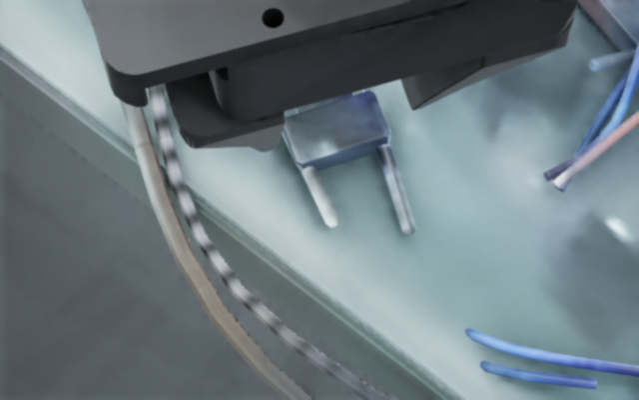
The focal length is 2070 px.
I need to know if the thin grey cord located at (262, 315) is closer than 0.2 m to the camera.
no

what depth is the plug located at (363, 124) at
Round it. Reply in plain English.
The distance between the camera and the plug located at (363, 124) comes out to 0.47 m.

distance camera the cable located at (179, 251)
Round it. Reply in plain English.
The range from the camera to the cable located at (179, 251) is 0.47 m.

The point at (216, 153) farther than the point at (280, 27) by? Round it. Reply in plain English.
The depth of the point at (216, 153) exceeds that of the point at (280, 27) by 0.11 m.

